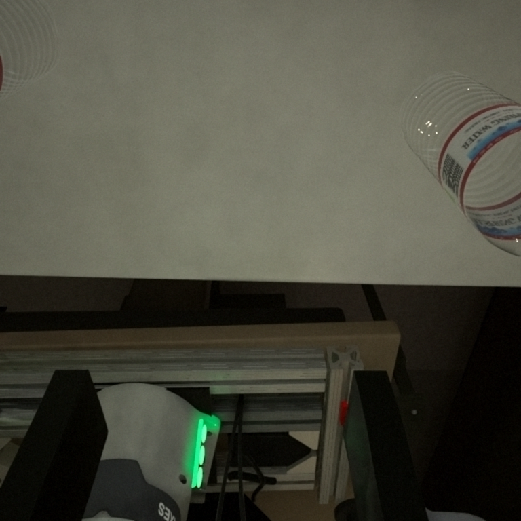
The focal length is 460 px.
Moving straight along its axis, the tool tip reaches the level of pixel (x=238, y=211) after 28 cm.
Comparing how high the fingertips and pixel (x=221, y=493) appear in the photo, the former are higher.
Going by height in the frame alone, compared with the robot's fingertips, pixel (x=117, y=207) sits higher.
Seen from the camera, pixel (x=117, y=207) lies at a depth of 39 cm.
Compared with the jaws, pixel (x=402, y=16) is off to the right.
